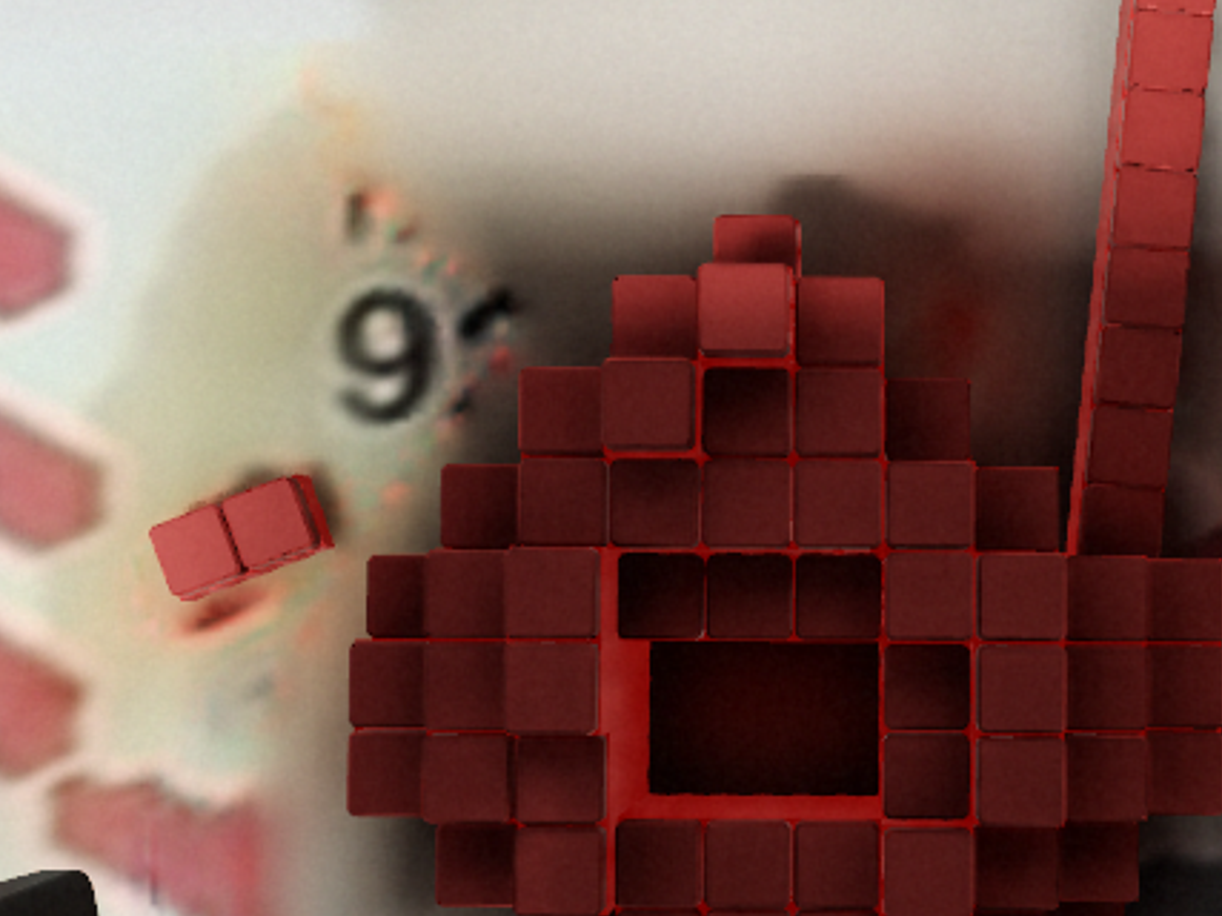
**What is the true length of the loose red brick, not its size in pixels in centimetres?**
Roughly 1.5 centimeters.

